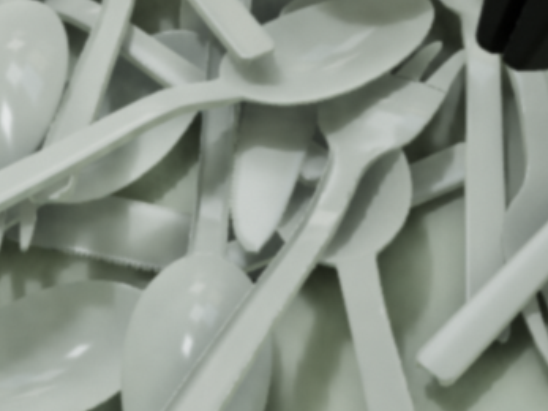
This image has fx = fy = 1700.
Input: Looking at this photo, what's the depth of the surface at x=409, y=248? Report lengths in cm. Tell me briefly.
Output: Approximately 37.6 cm.
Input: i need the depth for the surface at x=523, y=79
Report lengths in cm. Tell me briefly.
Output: 38.3 cm, roughly.
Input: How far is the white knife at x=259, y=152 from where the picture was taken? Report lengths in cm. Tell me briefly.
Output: Depth: 37.1 cm.
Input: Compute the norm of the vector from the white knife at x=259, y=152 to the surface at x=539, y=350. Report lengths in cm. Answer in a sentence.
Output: It's about 7.3 cm.
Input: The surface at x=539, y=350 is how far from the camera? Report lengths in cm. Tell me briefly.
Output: Depth: 35.2 cm.
